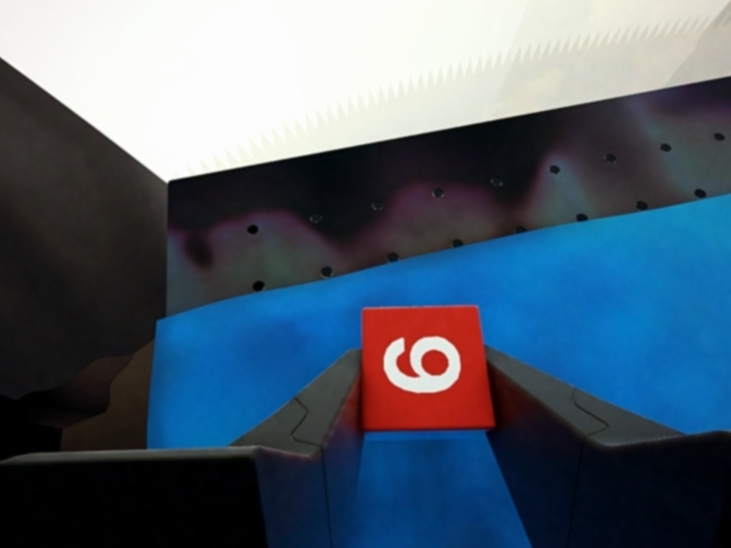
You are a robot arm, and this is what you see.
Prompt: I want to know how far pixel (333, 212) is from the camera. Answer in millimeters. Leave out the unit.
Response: 184

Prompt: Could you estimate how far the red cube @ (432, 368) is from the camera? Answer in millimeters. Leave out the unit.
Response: 91

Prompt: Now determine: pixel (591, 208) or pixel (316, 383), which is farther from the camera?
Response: pixel (591, 208)

